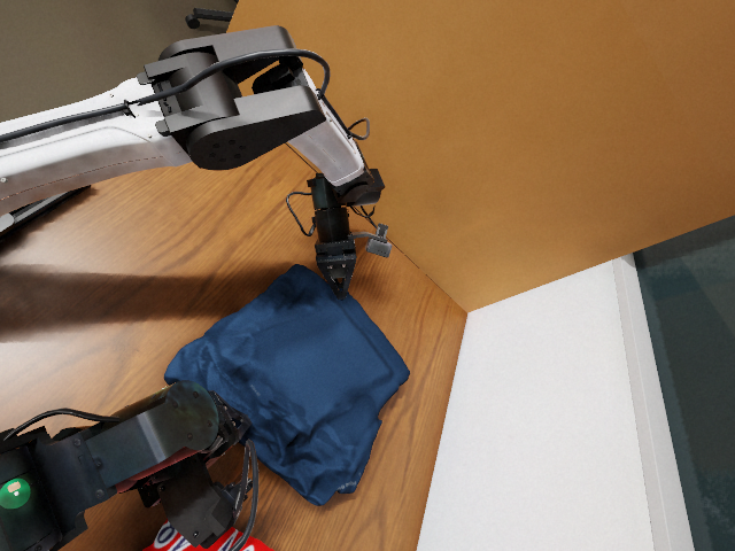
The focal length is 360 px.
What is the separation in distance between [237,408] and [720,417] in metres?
0.658

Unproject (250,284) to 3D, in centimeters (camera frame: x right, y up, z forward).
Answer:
(-19.5, -1.5, 61.4)

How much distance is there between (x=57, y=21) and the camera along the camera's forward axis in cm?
135.4

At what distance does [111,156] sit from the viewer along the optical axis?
31.3cm

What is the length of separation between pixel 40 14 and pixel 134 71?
0.298 m

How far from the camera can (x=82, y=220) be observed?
503mm

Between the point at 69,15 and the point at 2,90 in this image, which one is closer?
the point at 2,90

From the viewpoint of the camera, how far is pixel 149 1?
163.1cm

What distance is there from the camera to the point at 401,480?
0.648 m

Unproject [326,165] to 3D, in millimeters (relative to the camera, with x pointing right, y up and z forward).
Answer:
(-52, 143, 470)

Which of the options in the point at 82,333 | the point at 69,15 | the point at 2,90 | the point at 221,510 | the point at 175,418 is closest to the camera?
the point at 175,418

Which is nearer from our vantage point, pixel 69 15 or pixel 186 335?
pixel 186 335

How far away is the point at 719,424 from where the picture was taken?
46.3cm

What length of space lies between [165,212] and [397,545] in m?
0.659

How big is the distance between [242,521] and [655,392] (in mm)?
620

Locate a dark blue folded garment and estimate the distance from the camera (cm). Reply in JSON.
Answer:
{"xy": [292, 402], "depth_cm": 49.9}

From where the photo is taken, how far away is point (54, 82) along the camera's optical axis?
126.9 centimetres

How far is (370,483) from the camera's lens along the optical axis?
2.000ft
